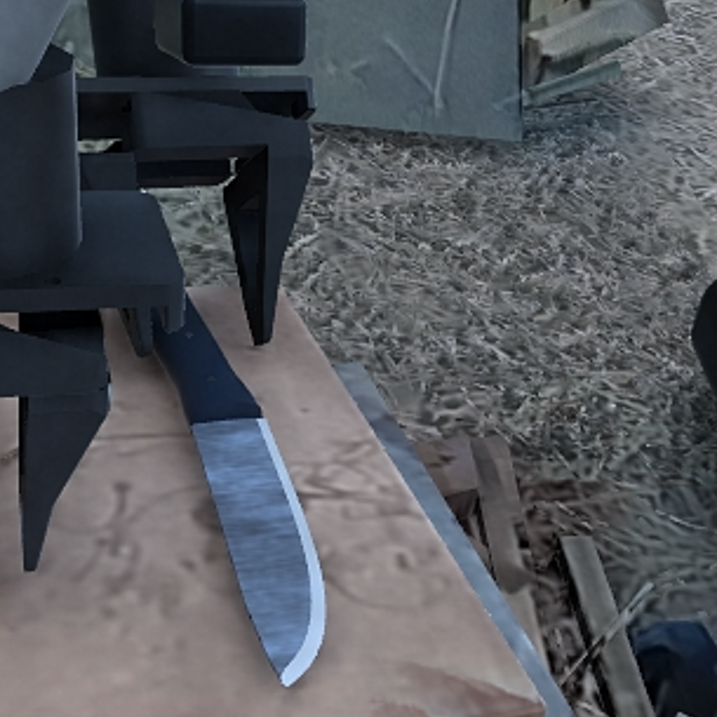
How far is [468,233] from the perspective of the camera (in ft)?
3.176

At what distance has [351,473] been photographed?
41.7cm

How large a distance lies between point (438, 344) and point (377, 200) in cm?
21.6

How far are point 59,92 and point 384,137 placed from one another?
2.795ft

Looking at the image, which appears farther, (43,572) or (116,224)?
(43,572)

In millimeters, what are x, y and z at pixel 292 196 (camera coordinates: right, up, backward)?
(-26, 64, -459)

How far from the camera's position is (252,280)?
19.16 inches

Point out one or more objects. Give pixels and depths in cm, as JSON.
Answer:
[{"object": "steel knife", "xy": [217, 421], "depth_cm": 42.3}]

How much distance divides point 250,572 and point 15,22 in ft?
0.574

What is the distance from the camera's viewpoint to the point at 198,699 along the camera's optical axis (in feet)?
1.026

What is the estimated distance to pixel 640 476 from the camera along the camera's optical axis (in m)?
0.752

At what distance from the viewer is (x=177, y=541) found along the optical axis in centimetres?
37.3

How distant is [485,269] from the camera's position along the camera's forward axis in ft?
3.068

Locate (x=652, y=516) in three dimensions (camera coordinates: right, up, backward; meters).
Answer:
(0.186, -0.100, -0.723)

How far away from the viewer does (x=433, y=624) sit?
34.8 centimetres

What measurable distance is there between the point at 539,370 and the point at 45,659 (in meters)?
0.552

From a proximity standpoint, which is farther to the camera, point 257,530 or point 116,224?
point 257,530
